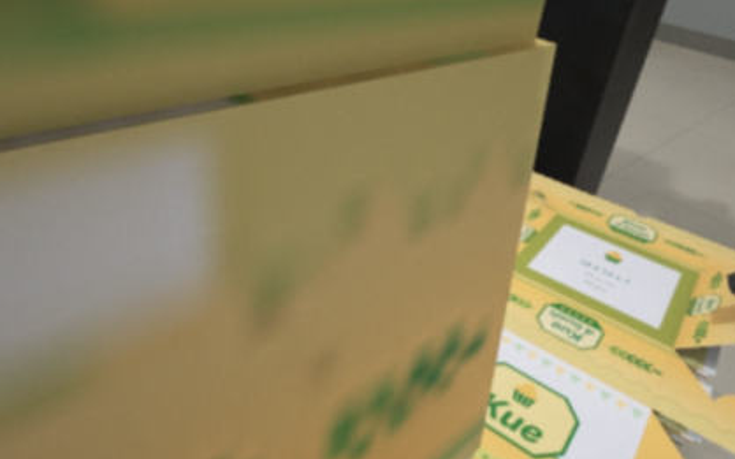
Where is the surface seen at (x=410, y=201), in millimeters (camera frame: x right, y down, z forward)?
(5, -3, 55)

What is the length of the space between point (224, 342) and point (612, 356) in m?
0.37

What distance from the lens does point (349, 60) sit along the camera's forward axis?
46 mm

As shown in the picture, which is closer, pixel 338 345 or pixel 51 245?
pixel 51 245

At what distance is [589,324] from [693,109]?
6.509ft

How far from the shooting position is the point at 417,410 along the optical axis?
2.80 inches

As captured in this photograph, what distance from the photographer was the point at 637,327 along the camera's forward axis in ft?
1.25

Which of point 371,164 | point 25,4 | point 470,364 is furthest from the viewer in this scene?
point 470,364

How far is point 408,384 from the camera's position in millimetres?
67

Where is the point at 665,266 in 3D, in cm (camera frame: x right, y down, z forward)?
(27.5, 3.4, 44.8)

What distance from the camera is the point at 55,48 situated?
31 millimetres

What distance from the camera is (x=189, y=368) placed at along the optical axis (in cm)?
4.4

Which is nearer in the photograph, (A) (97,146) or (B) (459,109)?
(A) (97,146)

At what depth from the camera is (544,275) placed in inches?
16.81

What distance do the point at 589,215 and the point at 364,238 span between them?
20.32 inches

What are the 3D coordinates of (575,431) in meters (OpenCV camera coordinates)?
(0.128, 0.124, 0.304)

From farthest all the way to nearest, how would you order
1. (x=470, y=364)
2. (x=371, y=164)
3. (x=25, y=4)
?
(x=470, y=364) > (x=371, y=164) > (x=25, y=4)

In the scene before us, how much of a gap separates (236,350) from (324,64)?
0.086ft

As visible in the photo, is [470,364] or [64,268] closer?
[64,268]

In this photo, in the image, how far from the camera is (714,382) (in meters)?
0.80

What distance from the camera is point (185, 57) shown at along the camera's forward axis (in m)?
0.04

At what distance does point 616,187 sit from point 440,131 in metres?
1.45

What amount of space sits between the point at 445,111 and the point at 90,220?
0.114 ft
